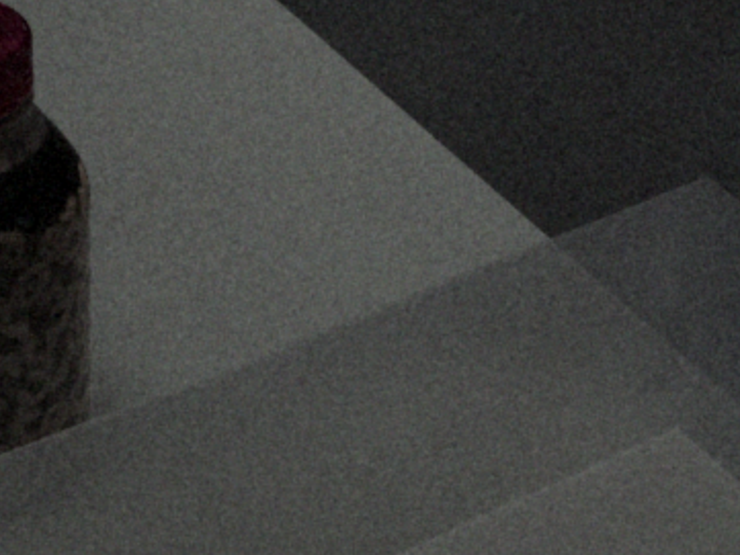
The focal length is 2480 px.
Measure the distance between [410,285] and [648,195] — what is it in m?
1.398

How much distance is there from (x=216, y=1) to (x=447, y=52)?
142.4 cm

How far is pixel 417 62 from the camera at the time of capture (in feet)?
7.501

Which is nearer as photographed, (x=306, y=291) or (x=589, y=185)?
(x=306, y=291)

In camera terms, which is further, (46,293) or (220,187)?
(220,187)

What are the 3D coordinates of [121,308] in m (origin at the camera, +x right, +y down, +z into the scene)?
(-0.075, 0.009, 0.749)

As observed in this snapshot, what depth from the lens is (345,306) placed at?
2.483 ft

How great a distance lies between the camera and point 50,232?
629 mm

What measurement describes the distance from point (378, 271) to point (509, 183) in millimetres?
1382

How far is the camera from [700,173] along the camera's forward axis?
217.5 cm

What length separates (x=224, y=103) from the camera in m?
0.839

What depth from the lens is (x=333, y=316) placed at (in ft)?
2.469

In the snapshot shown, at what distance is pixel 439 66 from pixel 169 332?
1.561 metres

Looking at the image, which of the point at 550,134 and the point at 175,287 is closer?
the point at 175,287

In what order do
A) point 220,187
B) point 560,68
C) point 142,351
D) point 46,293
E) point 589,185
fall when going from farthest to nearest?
point 560,68, point 589,185, point 220,187, point 142,351, point 46,293

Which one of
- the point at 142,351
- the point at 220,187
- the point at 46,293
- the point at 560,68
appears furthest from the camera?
the point at 560,68

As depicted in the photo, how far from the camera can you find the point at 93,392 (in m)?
0.719

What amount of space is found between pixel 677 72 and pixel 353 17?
309mm

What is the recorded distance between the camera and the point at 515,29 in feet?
7.677

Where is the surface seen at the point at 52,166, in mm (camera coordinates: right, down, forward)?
(-81, -28, 632)

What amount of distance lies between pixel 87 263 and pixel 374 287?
5.28 inches

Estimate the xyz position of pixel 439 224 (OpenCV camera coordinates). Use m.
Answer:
(0.022, -0.017, 0.792)

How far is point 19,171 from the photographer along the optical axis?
0.624 metres
